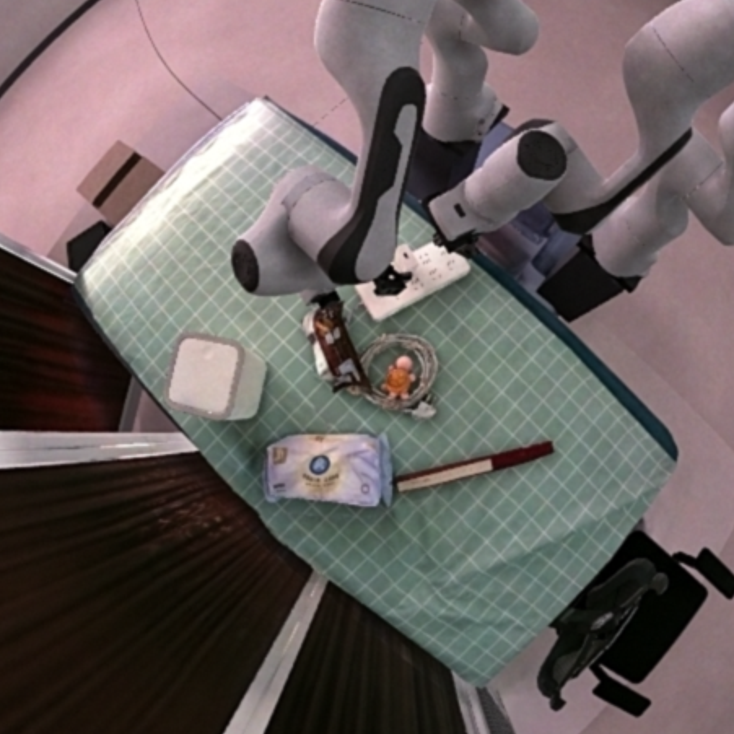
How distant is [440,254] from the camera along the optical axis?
844 mm

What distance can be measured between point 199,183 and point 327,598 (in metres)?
1.007

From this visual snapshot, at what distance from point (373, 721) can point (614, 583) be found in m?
0.700

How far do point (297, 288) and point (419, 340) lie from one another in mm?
354

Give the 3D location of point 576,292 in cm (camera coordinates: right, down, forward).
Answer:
(54.0, -19.5, 100.6)

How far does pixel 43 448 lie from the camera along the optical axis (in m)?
0.529

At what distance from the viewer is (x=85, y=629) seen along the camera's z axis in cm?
33.9

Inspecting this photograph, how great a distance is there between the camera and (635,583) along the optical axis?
77.1 centimetres

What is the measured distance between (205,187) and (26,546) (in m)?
0.852

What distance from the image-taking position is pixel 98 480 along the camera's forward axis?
0.618m

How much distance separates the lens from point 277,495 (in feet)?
2.500

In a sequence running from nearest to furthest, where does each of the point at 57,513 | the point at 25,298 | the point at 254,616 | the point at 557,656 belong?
1. the point at 57,513
2. the point at 254,616
3. the point at 557,656
4. the point at 25,298

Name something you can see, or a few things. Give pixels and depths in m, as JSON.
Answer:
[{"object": "brown snack bag", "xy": [321, 326], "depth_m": 0.836}, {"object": "wet wipes pack", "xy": [358, 464], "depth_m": 0.776}, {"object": "office chair", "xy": [635, 617], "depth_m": 0.975}, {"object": "dark red folding fan", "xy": [515, 459], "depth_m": 0.804}, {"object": "grey coiled power cord", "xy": [383, 342], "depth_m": 0.850}, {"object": "white bin", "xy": [196, 370], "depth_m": 0.707}]

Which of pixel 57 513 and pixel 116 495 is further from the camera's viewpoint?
pixel 116 495

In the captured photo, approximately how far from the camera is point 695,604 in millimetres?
960

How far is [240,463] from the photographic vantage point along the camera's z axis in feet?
2.758

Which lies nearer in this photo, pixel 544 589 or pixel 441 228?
pixel 441 228

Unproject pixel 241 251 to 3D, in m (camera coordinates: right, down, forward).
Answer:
(-0.154, -0.141, 0.499)
